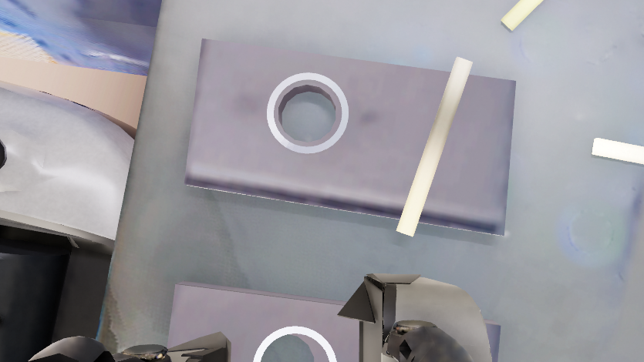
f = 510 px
Estimate how far from the lens point (72, 269) is.
Answer:
70.8 cm
If you measured from the camera, would point (28, 343) or the purple-grey rectangular block near (224, 136) be closer?
Answer:
the purple-grey rectangular block near (224, 136)
Which is further into the scene, the thin washer near (290, 145) or point (103, 225)?
Answer:
point (103, 225)
How far back from point (423, 336) is point (429, 166) along the optical axis?
Answer:
8.2 cm
Looking at this photo, what's the depth of point (507, 154)?
Answer:
16.1 cm
Depth to point (29, 303), please.
Answer:
70.4 cm
